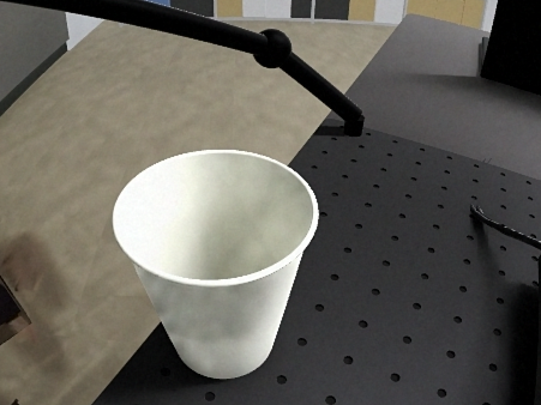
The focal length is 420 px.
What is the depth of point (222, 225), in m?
0.24
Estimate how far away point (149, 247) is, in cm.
21.0
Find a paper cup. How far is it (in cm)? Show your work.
Position in the image: (217, 213)
Edge pixels: (179, 154), (277, 330)
Apparent size = sqrt((277 - 179)^2 + (330 - 154)^2) = 201 px
Physical size ≈ 10.2 cm
Depth = focal length * physical size / apparent size = 420 * 10.2 / 201 = 21.3 cm
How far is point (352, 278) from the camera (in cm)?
27.7
